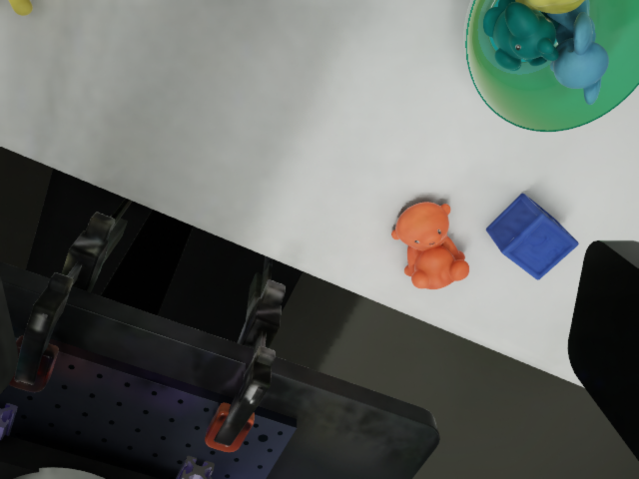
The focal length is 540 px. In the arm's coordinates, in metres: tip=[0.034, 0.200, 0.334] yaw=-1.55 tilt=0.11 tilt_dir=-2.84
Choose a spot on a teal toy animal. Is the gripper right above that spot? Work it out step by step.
Teal toy animal: at (530, 33)
Going straight down, the gripper lands at: (300, 26)
Gap right in the picture ≈ 0.177 m
Gap up in the picture ≈ 0.001 m
Picture right, in the arm's axes = (cos(yaw), sin(yaw)) = (cos(-1.55), sin(-1.55)) = (0.021, -1.000)
Picture up, in the arm's axes = (-sin(yaw), cos(yaw)) = (1.000, 0.021)
Move = gap right × picture right + gap up × picture up = 0.177 × (0.021, -1.000) + 0.001 × (1.000, 0.021) = (0.005, -0.177) m
Target = tip + move = (0.034, 0.200) + (0.005, -0.177) = (0.039, 0.023) m
Distance to move = √(0.005² + (-0.177)²) = 0.177 m
Lined up (within 0.02 m)? 0.177 ≥ 0.02, so no
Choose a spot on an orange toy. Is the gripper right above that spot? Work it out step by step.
Orange toy: at (428, 239)
Going straight down, the gripper lands at: (300, 26)
Gap right in the picture ≈ 0.123 m
Gap up in the picture ≈ -0.191 m
Picture right, in the arm's axes = (cos(yaw), sin(yaw)) = (cos(-1.55), sin(-1.55)) = (0.021, -1.000)
Picture up, in the arm's axes = (-sin(yaw), cos(yaw)) = (1.000, 0.021)
Move = gap right × picture right + gap up × picture up = 0.123 × (0.021, -1.000) + (-0.191) × (1.000, 0.021) = (-0.188, -0.127) m
Target = tip + move = (0.034, 0.200) + (-0.188, -0.127) = (-0.154, 0.073) m
Distance to move = √((-0.188)² + (-0.127)²) = 0.227 m
Lined up (within 0.02 m)? 0.227 ≥ 0.02, so no
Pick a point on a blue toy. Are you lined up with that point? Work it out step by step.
Blue toy: at (580, 55)
Going straight down, the gripper lands at: (300, 26)
Gap right in the picture ≈ 0.211 m
Gap up in the picture ≈ -0.012 m
Picture right, in the arm's axes = (cos(yaw), sin(yaw)) = (cos(-1.55), sin(-1.55)) = (0.021, -1.000)
Picture up, in the arm's axes = (-sin(yaw), cos(yaw)) = (1.000, 0.021)
Move = gap right × picture right + gap up × picture up = 0.211 × (0.021, -1.000) + (-0.012) × (1.000, 0.021) = (-0.008, -0.211) m
Target = tip + move = (0.034, 0.200) + (-0.008, -0.211) = (0.026, -0.011) m
Distance to move = √((-0.008)² + (-0.211)²) = 0.211 m
Lined up (within 0.02 m)? 0.211 ≥ 0.02, so no
